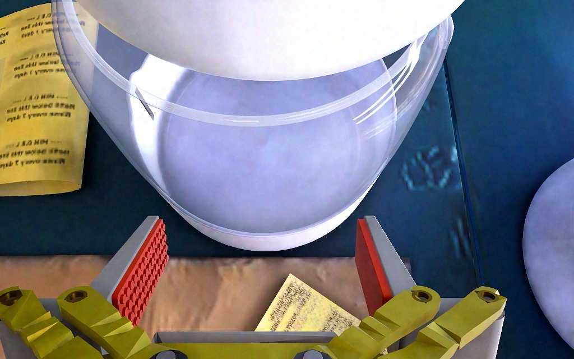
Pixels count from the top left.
Along the camera's viewing axis, pixel (571, 281) is 270 mm out.
The distance between the camera and pixel (356, 81) comes out to 351 mm.
The segment joining pixel (463, 255) and pixel (462, 7) has a length of 226 mm.
Seen from the camera, pixel (557, 309) lies at a depth of 292 mm.
In the comparison between pixel (463, 255) and pixel (462, 7), the closer to the camera is pixel (463, 255).
The vector from pixel (571, 281) to pixel (440, 166) has a length of 124 mm.
